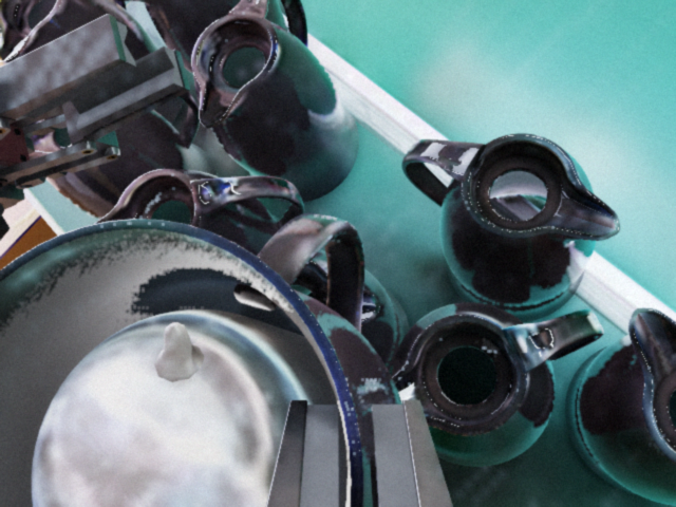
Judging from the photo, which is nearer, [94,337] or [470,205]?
[94,337]

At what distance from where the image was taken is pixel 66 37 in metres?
0.265

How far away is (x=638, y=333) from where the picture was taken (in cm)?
38.0

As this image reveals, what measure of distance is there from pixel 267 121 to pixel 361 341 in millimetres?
346

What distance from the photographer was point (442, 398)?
1.361 ft

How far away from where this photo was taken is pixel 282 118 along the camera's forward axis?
20.82 inches

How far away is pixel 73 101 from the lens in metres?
0.316

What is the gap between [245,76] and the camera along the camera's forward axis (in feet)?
2.076

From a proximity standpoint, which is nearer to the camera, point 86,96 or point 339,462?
point 339,462

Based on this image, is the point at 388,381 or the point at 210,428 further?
the point at 388,381

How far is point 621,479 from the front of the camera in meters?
0.431

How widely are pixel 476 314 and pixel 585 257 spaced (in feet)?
0.384

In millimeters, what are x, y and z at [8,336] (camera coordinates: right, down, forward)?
(-98, 25, 184)

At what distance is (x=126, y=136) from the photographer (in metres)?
0.553

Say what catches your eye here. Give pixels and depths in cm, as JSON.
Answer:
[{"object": "black kettle shell", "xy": [520, 369], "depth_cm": 39.0}, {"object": "empty kettle shell", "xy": [302, 111], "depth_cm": 53.8}]

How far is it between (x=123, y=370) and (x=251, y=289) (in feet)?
0.177

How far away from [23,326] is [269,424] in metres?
0.082

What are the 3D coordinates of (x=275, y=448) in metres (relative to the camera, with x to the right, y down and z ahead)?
(-0.017, 0.051, 0.163)
